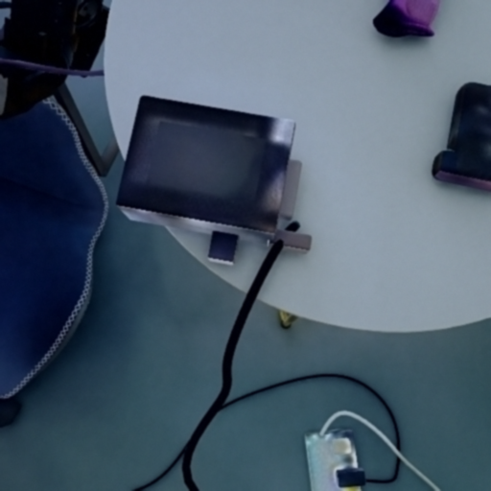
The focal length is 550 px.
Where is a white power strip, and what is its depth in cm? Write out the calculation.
Location: (340, 470)
Edge pixels: (307, 464), (357, 458)
Span in the image = √((357 - 307)² + (464 - 458)²) = 50 px
Physical span ≈ 9.5 cm
Distance = focal length · physical span / span in the image = 550 · 9.5 / 50 = 104.5 cm
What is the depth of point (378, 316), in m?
0.46
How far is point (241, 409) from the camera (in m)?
1.11
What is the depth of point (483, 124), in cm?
46.1
